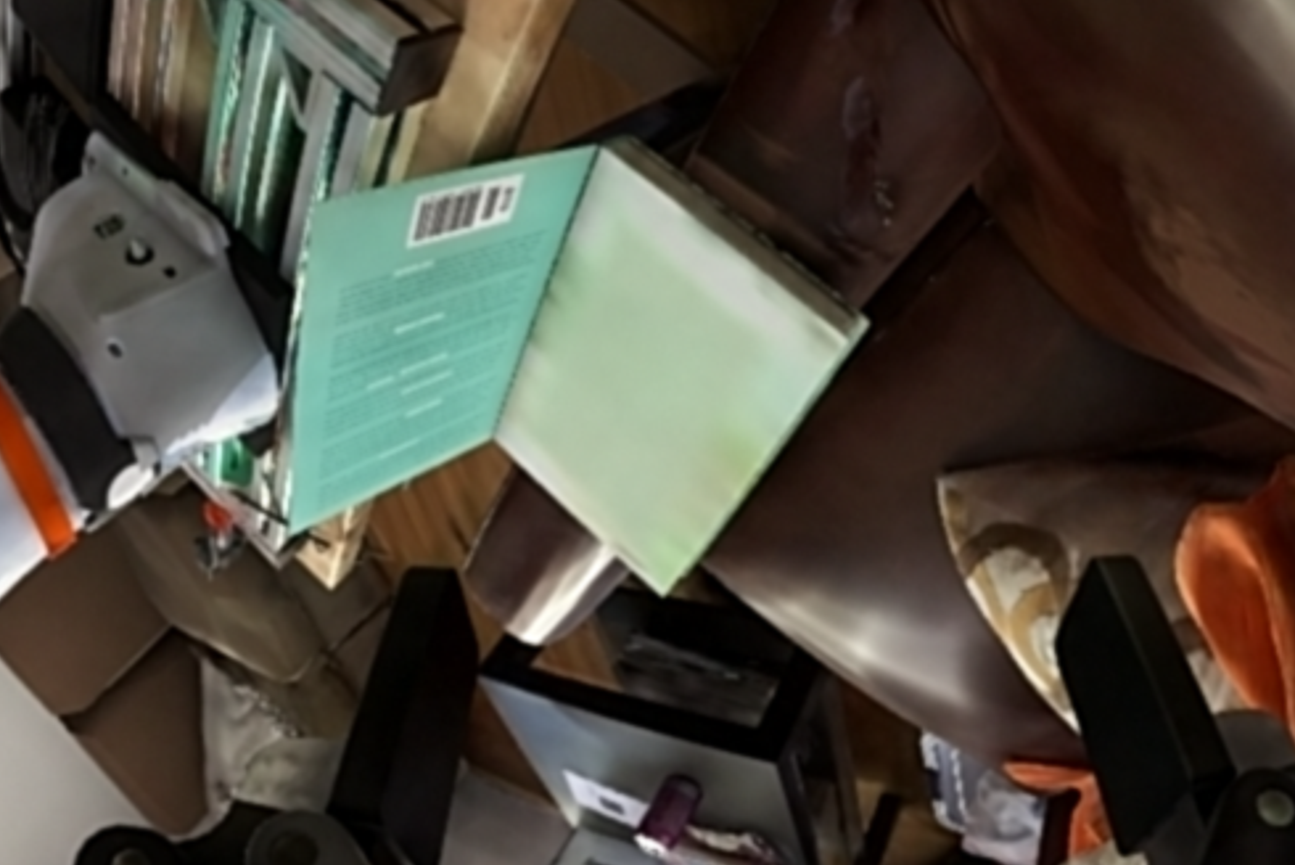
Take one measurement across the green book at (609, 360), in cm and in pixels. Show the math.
True size ≈ 24.0 cm
Edges: (301, 310), (819, 394)
Apparent size = √((819 − 301)² + (394 − 310)²) = 525 px
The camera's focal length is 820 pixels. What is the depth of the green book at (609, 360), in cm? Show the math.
Depth = focal length × true size / apparent size = 820 × 24.0 / 525 = 37.5 cm
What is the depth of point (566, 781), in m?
1.363
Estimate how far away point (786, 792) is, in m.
1.045
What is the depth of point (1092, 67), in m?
0.219
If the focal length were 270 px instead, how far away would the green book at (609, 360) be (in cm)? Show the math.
Depth = focal length × true size / apparent size = 270 × 24.0 / 525 = 12.3 cm
